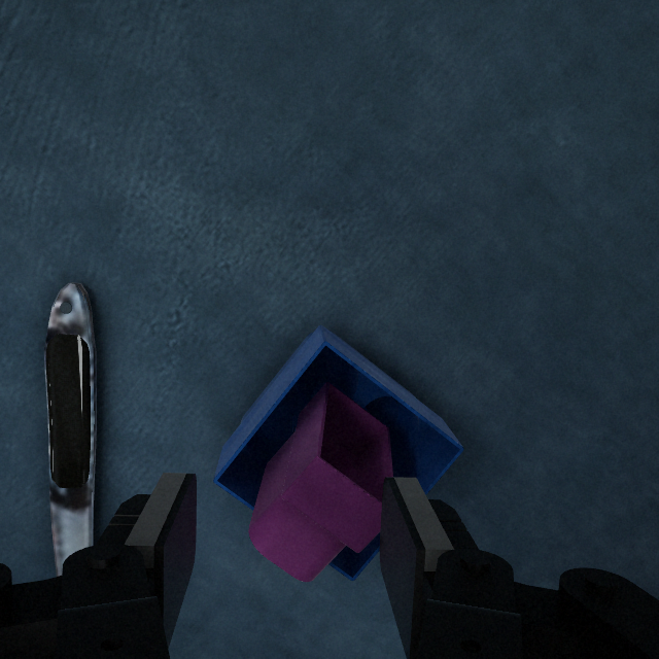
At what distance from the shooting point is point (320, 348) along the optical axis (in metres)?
0.233

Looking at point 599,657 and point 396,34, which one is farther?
point 396,34

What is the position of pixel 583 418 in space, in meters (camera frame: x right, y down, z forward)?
(0.111, 0.039, 0.303)

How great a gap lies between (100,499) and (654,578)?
0.820 ft

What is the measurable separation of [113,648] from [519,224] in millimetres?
245

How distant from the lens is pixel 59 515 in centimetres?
28.6

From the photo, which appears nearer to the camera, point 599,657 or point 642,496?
point 599,657

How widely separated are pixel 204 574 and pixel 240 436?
3.53 inches

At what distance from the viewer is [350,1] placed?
270mm

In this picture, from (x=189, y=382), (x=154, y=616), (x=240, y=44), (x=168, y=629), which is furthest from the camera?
(x=189, y=382)

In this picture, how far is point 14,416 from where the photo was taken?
28.9 centimetres

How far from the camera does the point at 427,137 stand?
0.920ft

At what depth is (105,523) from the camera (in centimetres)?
29.8

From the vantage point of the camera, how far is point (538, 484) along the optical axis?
1.008 ft

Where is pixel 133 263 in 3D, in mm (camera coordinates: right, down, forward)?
(-79, -27, 281)

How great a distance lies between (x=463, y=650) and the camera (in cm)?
8.2

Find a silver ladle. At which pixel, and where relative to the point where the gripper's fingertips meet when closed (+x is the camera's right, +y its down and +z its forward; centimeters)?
(76, 457), offset (-9.3, 0.9, 13.0)

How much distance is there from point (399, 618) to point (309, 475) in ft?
0.263
